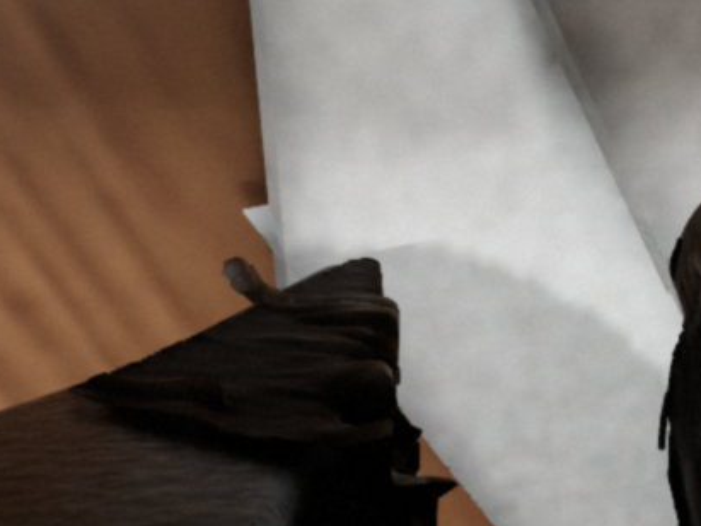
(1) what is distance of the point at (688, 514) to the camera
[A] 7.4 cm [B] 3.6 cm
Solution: A
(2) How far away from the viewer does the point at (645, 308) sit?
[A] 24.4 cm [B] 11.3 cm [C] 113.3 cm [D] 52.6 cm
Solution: B
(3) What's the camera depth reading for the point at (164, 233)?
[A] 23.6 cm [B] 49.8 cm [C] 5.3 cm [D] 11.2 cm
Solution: D
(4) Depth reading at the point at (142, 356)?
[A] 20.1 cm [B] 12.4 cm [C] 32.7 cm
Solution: B
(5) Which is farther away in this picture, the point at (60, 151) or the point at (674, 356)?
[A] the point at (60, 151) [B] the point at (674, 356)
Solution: A
